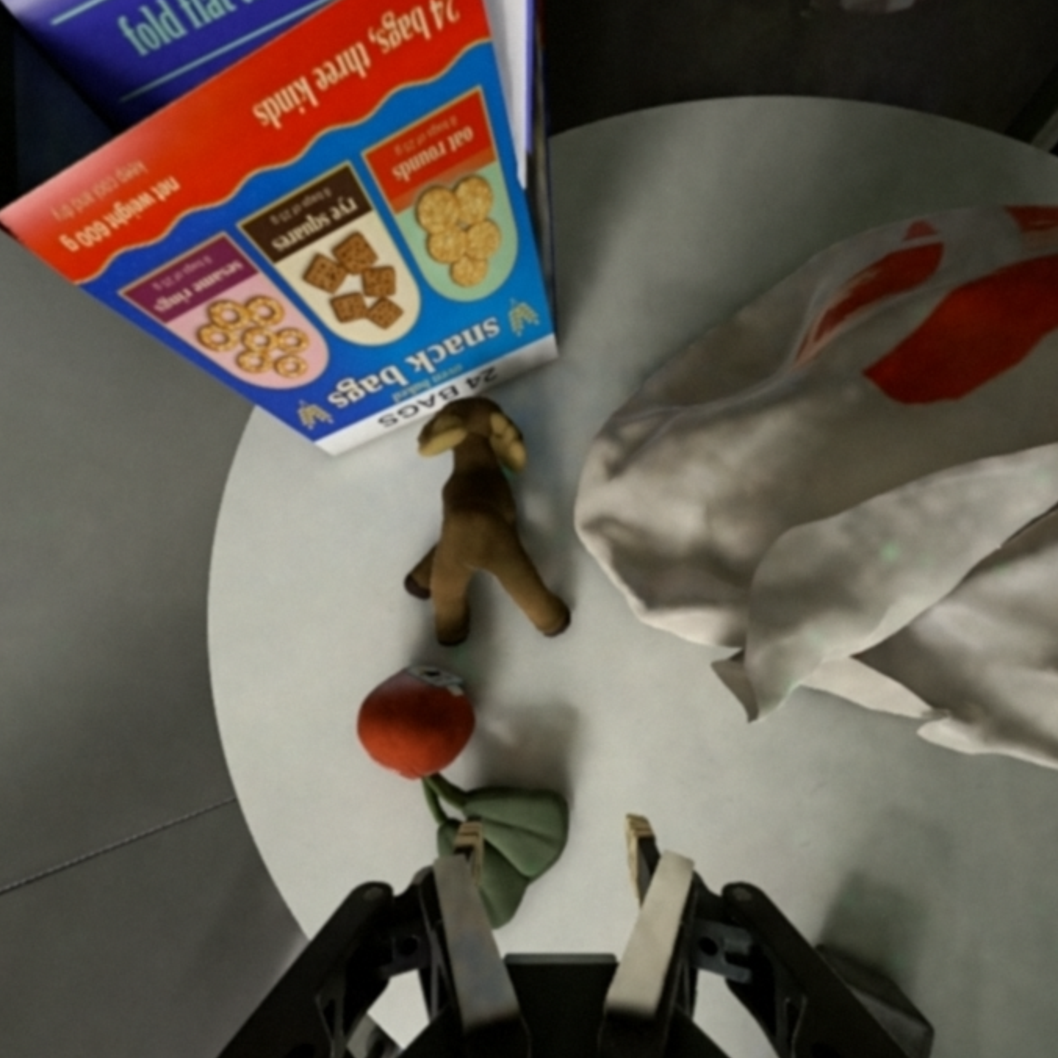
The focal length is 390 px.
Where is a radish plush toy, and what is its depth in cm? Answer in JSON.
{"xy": [420, 736], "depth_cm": 25.6}
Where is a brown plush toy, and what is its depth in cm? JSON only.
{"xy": [489, 440], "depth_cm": 31.7}
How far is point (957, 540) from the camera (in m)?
0.15
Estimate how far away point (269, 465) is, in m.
0.40
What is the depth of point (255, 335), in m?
0.25
